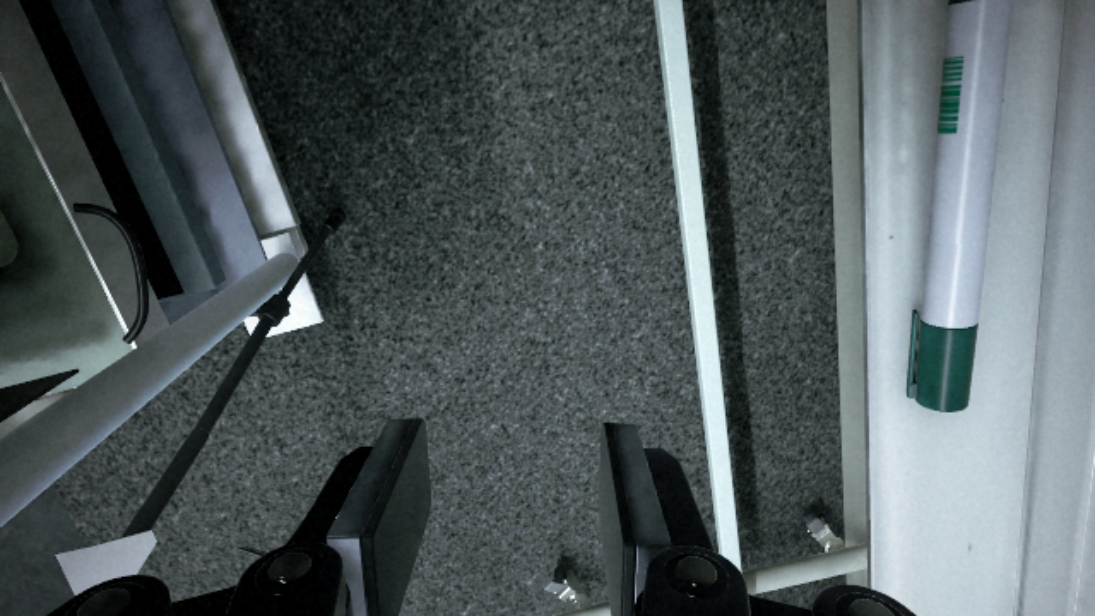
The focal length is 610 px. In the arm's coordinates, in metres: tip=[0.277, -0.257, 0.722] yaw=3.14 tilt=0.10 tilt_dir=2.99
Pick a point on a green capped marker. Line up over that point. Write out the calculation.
Green capped marker: pixel (962, 88)
Where the gripper would land: (485, 157)
Offset right in the picture ≈ 0.144 m
Offset up in the picture ≈ 0.072 m
Picture right, in the arm's axes = (cos(yaw), sin(yaw)) = (cos(3.14), sin(3.14)) = (-1.000, 0.002)
Picture up, in the arm's axes = (-sin(yaw), cos(yaw)) = (-0.002, -1.000)
Move = offset right × picture right + offset up × picture up = 0.144 × (-1.000, 0.002) + 0.072 × (-0.002, -1.000) = (-0.144, -0.072) m
New position = tip + move = (0.277, -0.257) + (-0.144, -0.072) = (0.133, -0.329) m
Distance to move = √((-0.144)² + (-0.072)²) = 0.161 m
Lined up before the move (within 0.02 m)? 0.161 ≥ 0.02, so no
